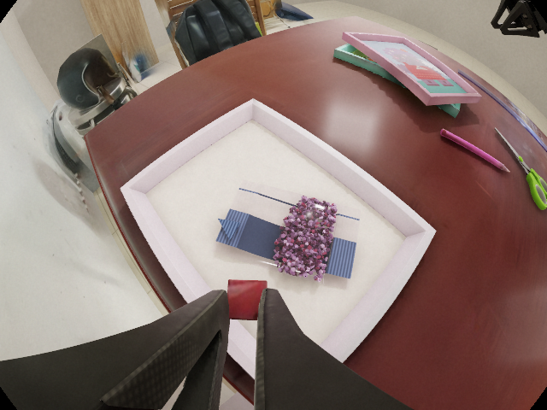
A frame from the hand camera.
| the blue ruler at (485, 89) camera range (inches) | 10.1 |
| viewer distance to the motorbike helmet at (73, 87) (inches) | 19.2 |
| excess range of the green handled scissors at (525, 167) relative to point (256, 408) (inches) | 5.6 |
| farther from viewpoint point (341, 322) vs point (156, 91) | point (156, 91) |
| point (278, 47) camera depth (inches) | 11.1 |
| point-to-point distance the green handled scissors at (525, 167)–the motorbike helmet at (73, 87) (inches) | 44.5 |
